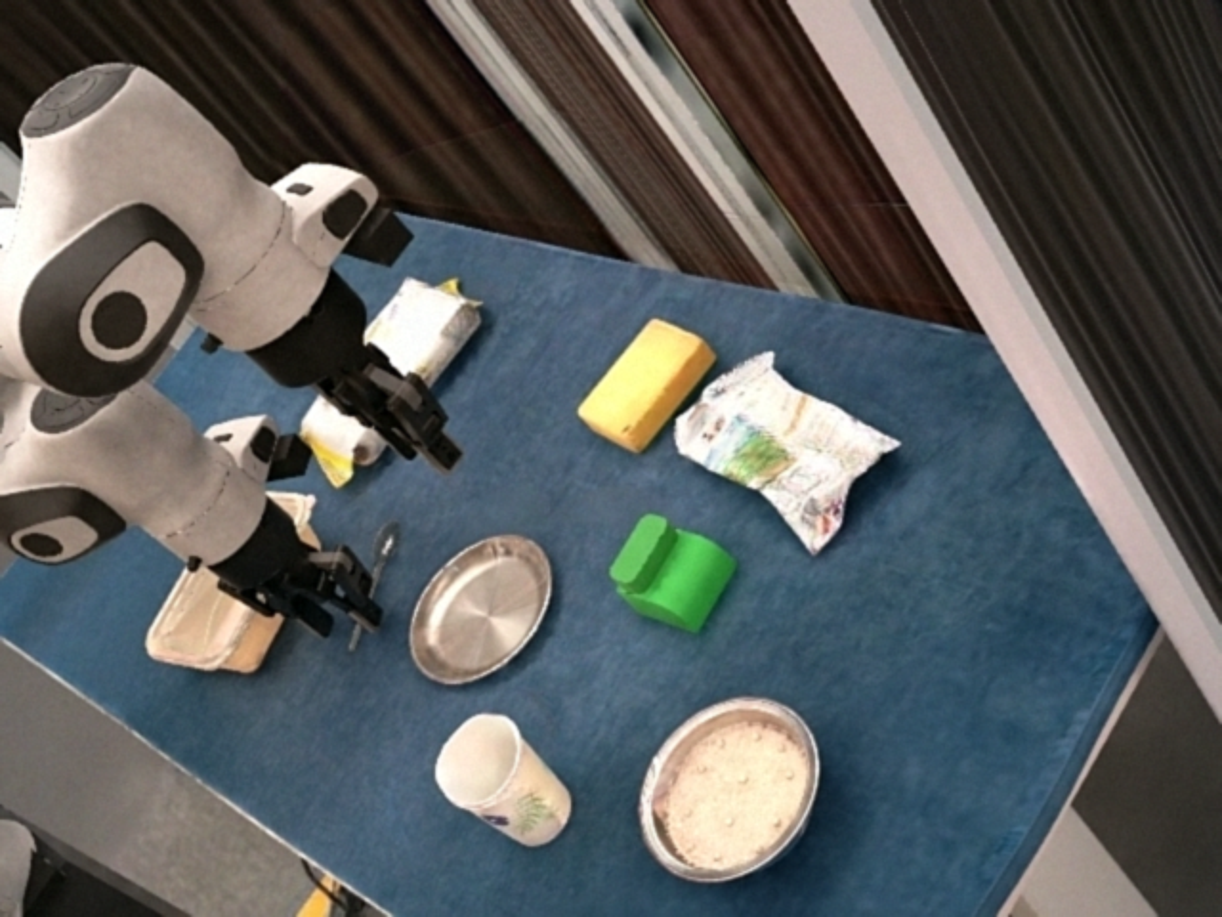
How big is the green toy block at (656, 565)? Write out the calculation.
True span ≈ 7.9 cm
Edges: (624, 547), (715, 600)
Span in the image = √((715 − 624)² + (600 − 547)²) = 105 px
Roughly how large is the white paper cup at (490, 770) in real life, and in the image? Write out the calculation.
True span ≈ 10.4 cm
Edges: (454, 734), (555, 835)
Span in the image = √((555 − 454)² + (835 − 734)²) = 143 px
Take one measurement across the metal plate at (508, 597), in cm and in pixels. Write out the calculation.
True span ≈ 14.0 cm
Edges: (420, 670), (542, 548)
Span in the image = √((542 − 420)² + (670 − 548)²) = 173 px
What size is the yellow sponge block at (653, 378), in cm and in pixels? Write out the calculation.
True span ≈ 11.2 cm
Edges: (606, 437), (690, 333)
Span in the image = √((690 − 606)² + (437 − 333)²) = 134 px
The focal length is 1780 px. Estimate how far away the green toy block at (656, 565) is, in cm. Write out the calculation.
Depth = focal length × true span ÷ span in the image = 1780 × 7.9 ÷ 105 = 133.9 cm
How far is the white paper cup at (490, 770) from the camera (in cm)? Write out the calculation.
Depth = focal length × true span ÷ span in the image = 1780 × 10.4 ÷ 143 = 129.5 cm
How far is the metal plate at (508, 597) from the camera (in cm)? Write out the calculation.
Depth = focal length × true span ÷ span in the image = 1780 × 14.0 ÷ 173 = 144.0 cm
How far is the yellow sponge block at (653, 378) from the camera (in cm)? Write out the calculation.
Depth = focal length × true span ÷ span in the image = 1780 × 11.2 ÷ 134 = 148.8 cm
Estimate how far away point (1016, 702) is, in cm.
115.3
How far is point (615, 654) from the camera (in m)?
1.360
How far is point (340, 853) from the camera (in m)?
1.393
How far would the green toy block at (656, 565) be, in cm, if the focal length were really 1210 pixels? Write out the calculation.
Depth = focal length × true span ÷ span in the image = 1210 × 7.9 ÷ 105 = 91.0 cm
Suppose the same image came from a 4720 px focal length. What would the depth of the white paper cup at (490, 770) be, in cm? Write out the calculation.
Depth = focal length × true span ÷ span in the image = 4720 × 10.4 ÷ 143 = 343.3 cm
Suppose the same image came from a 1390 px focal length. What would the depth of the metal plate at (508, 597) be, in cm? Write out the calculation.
Depth = focal length × true span ÷ span in the image = 1390 × 14.0 ÷ 173 = 112.5 cm
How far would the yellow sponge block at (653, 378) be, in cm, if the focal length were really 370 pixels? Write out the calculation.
Depth = focal length × true span ÷ span in the image = 370 × 11.2 ÷ 134 = 30.9 cm
